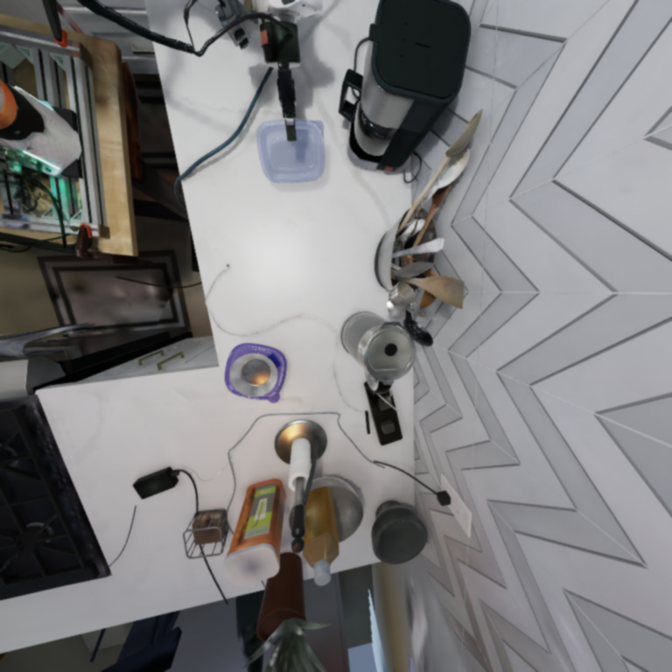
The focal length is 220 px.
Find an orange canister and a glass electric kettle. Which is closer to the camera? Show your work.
Orange canister: at (241, 569), depth ≈ 58.3 cm
Glass electric kettle: at (390, 358), depth ≈ 50.0 cm
Comparison: 50.0 < 58.3
Closer: glass electric kettle
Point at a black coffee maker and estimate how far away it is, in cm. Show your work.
Position in the image: (405, 98)
Edge pixels: (363, 78), (455, 97)
Span in pixels = √((455 - 363)² + (97 - 78)²) = 94 px
True span ≈ 17.2 cm
Distance = focal length × true span / span in pixels = 220 × 17.2 / 94 = 40.3 cm
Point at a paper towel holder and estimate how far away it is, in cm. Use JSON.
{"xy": [293, 446], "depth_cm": 72.6}
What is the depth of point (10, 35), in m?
0.60
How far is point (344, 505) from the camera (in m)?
0.83
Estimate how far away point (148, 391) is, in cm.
67.6
